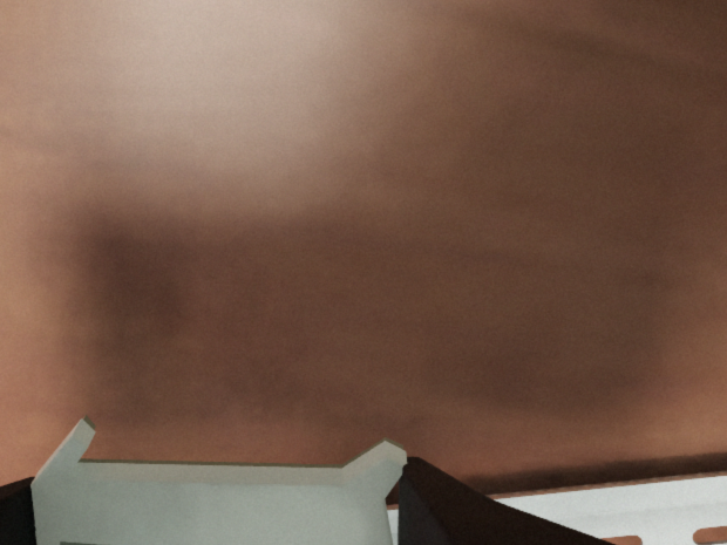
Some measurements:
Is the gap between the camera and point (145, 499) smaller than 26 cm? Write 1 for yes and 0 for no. 1
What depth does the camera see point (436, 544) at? 9.1 cm
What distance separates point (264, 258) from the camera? 17.6 cm
